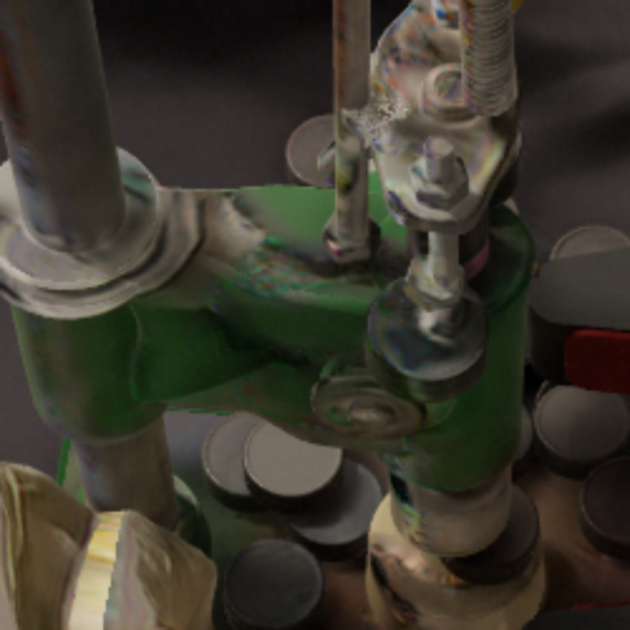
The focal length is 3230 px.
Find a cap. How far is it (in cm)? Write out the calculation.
Pixel: (253, 590)
Edge pixels: (221, 592), (325, 592)
Span in pixels = 325 - 221 = 104 px
Actual span: about 3.3 cm
Distance = focal length * actual span / span in pixels = 3230 * 3.3 / 104 = 102.5 cm
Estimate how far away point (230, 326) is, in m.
0.917
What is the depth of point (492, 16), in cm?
79.0
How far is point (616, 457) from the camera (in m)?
1.084
